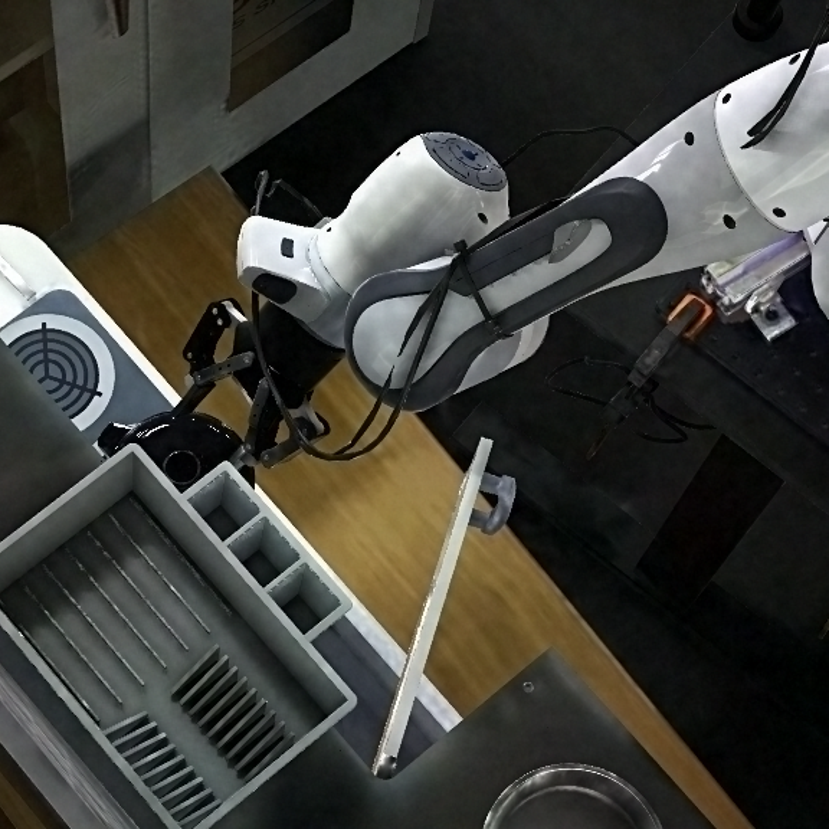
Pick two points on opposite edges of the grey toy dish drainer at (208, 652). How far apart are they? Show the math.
Actual size ≈ 23.5 cm
Edges: (72, 487), (294, 756)
Size in pixels = √((294 − 72)² + (756 − 487)²) = 349 px
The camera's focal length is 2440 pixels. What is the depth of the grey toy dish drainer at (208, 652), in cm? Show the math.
Depth = focal length × actual size / size in pixels = 2440 × 23.5 / 349 = 164.3 cm
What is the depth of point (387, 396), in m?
1.718
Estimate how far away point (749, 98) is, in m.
1.598
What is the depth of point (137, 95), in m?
2.775
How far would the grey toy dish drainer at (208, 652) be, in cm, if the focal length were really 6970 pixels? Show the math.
Depth = focal length × actual size / size in pixels = 6970 × 23.5 / 349 = 469.3 cm
